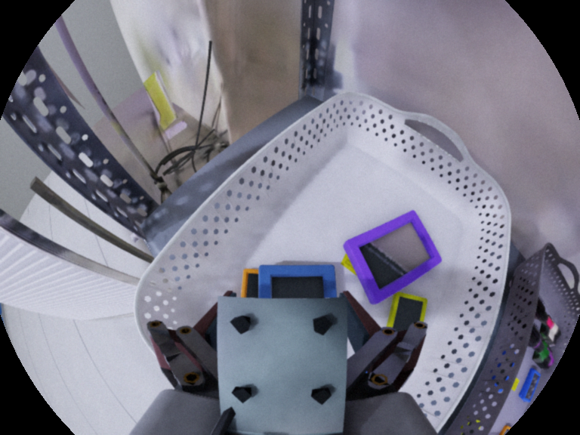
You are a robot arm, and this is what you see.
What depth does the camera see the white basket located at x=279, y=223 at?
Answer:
Around 0.227 meters
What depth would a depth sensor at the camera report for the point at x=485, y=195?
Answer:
Around 0.185 meters
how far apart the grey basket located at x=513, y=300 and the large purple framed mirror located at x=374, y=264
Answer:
Around 0.228 meters
